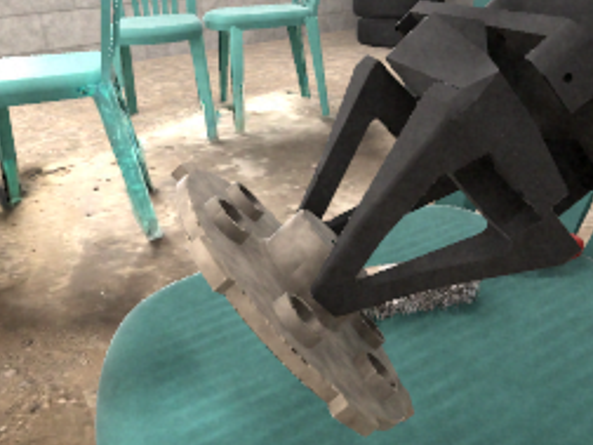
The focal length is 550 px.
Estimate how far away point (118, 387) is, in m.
0.34
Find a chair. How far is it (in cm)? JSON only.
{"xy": [149, 31], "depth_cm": 180.5}
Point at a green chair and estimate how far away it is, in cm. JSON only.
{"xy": [31, 83], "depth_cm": 116.6}
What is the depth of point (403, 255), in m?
0.45
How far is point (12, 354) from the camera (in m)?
0.98
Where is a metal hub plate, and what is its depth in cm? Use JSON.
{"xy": [356, 380], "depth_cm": 17.9}
